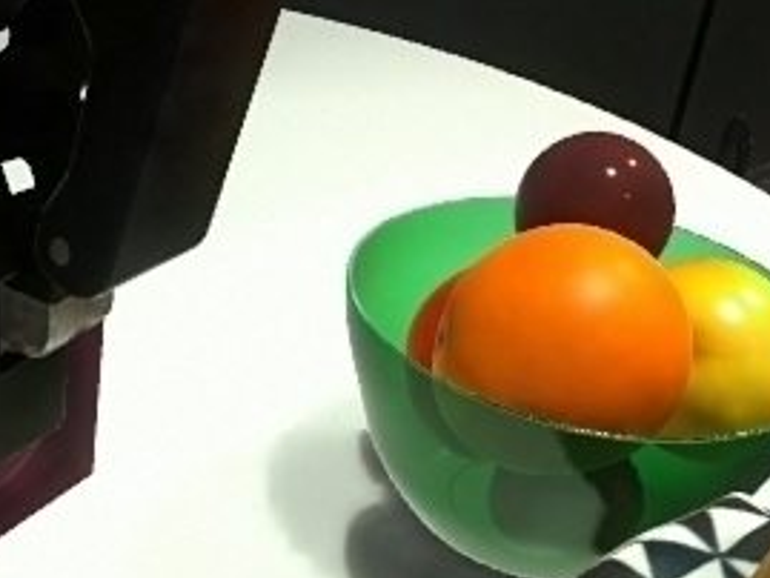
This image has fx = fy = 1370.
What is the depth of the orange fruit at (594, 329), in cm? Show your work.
Physical size ≈ 6.8 cm
Endpoints: (452, 289), (692, 358)
Size in the image = √((692 - 452)² + (358 - 289)²) = 250 px
Depth = focal length · physical size / size in the image = 1370 · 6.8 / 250 = 37.3 cm
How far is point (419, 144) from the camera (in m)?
0.752
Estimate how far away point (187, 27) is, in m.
0.170
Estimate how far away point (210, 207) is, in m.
0.207
